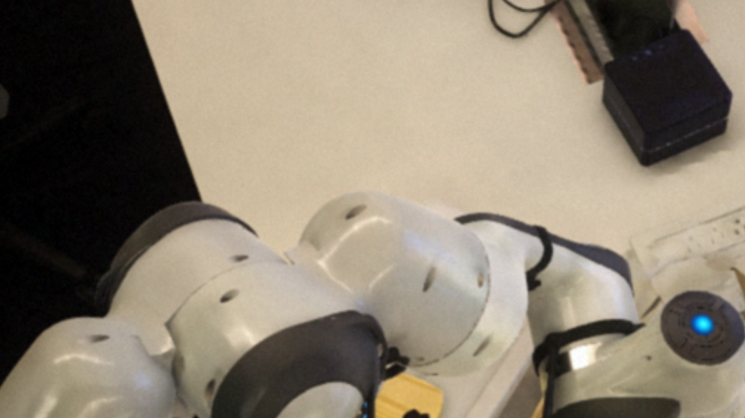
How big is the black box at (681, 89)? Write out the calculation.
Physical span ≈ 13.9 cm
Endpoints: (613, 120), (719, 73)
Apparent span = √((719 - 613)² + (120 - 73)²) = 116 px
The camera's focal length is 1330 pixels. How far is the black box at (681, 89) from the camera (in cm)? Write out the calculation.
Distance from the camera = focal length · physical span / apparent span = 1330 · 13.9 / 116 = 159.4 cm
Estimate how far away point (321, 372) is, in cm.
78.8
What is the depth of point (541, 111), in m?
1.670
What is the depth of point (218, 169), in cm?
169.0
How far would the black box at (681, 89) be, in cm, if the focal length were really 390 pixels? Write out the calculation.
Distance from the camera = focal length · physical span / apparent span = 390 · 13.9 / 116 = 46.7 cm
